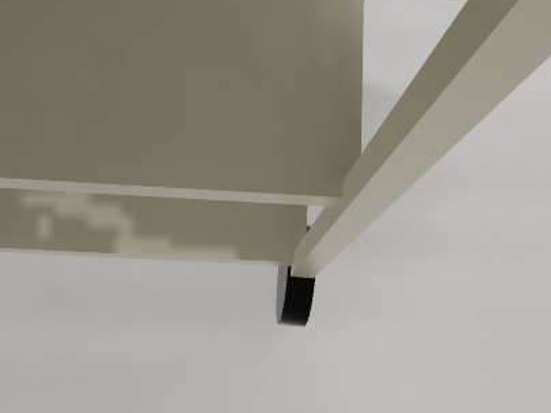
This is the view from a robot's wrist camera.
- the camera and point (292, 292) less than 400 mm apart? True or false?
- false
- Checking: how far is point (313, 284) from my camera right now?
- about 726 mm
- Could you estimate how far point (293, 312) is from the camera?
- about 739 mm
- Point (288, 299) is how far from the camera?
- about 729 mm
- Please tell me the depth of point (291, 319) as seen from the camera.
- about 747 mm
